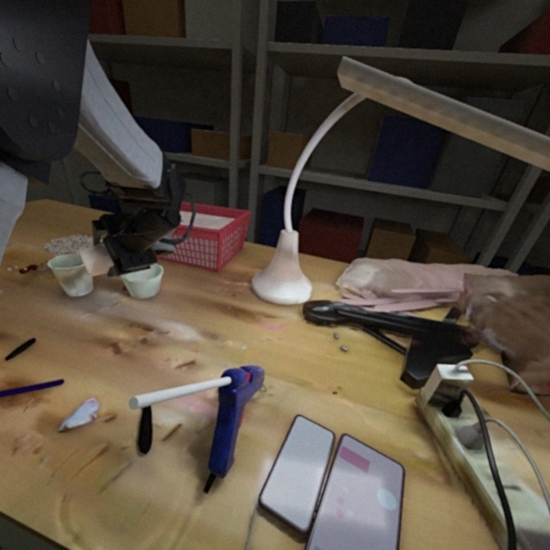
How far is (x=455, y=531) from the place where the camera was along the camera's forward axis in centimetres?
26.7

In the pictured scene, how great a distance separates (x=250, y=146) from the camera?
4.498 ft

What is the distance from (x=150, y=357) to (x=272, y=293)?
274 millimetres

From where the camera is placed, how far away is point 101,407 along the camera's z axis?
34.1 centimetres

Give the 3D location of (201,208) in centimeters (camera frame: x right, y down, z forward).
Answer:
(-23.0, -20.8, 80.4)

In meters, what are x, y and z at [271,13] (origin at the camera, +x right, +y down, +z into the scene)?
(-0.014, -1.208, 1.189)

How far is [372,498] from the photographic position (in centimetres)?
27.5

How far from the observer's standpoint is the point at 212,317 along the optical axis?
527 millimetres

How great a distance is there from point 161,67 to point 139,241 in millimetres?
1586

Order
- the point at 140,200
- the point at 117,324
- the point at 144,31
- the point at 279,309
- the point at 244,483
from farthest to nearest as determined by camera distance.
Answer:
the point at 144,31 > the point at 279,309 > the point at 117,324 > the point at 140,200 > the point at 244,483

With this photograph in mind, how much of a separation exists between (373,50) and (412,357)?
98.8 centimetres

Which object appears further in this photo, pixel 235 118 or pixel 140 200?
pixel 235 118

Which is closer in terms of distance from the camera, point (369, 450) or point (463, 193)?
point (369, 450)

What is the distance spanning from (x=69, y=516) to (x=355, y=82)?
20.16 inches

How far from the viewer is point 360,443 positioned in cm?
32.5

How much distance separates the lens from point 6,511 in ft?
0.802

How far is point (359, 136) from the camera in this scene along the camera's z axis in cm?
133.8
